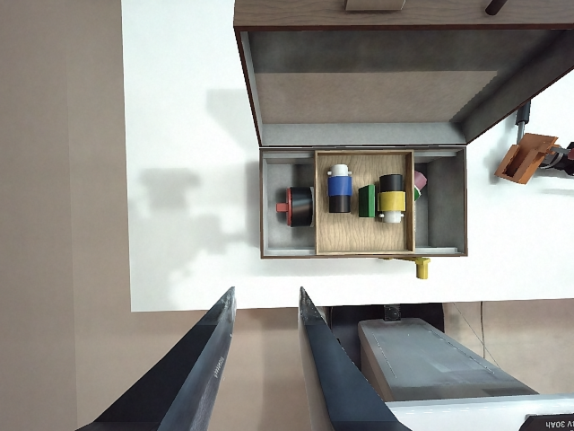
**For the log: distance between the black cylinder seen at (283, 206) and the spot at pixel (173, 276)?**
As the crow flies, the black cylinder seen at (283, 206) to the spot at pixel (173, 276) is 9.0 inches.

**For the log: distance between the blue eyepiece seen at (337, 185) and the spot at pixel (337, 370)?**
As the crow flies, the blue eyepiece seen at (337, 185) to the spot at pixel (337, 370) is 9.0 inches.

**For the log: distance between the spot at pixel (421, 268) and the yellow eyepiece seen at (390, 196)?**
As the crow flies, the spot at pixel (421, 268) to the yellow eyepiece seen at (390, 196) is 4.2 inches.

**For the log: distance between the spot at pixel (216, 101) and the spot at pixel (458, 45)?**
As the crow flies, the spot at pixel (216, 101) to the spot at pixel (458, 45) is 12.9 inches.

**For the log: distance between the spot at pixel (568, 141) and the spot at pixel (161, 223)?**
As the crow flies, the spot at pixel (568, 141) to the spot at pixel (161, 223) is 27.9 inches.

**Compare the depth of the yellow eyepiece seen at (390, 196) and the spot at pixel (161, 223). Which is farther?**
Comparing how far the yellow eyepiece seen at (390, 196) and the spot at pixel (161, 223) are from the camera, the farther is the spot at pixel (161, 223).

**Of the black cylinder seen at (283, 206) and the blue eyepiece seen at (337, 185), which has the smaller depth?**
The nearer to the camera, of the black cylinder seen at (283, 206) and the blue eyepiece seen at (337, 185), is the blue eyepiece.

